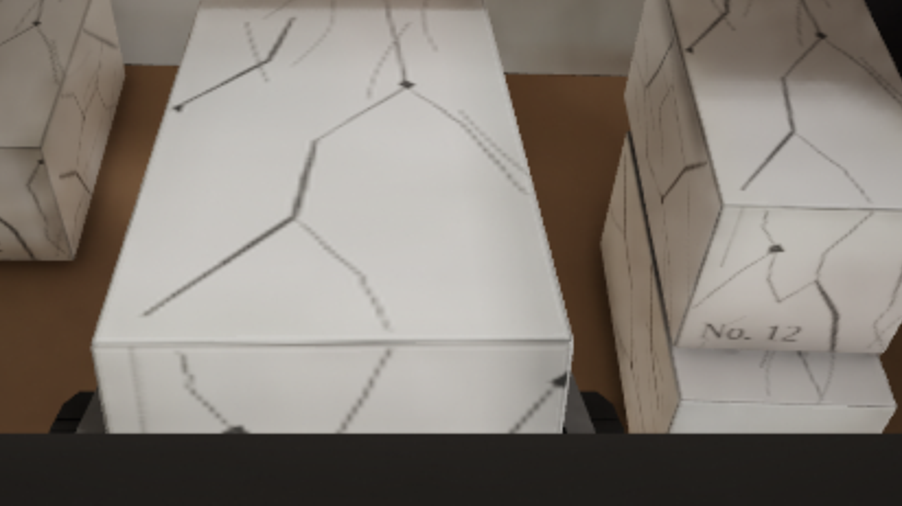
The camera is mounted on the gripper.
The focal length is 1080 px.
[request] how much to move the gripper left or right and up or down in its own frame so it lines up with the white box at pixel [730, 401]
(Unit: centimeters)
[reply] It's 13.5 cm to the right and 8.1 cm down.
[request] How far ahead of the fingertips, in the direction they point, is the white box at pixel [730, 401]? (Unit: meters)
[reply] Approx. 0.145 m.
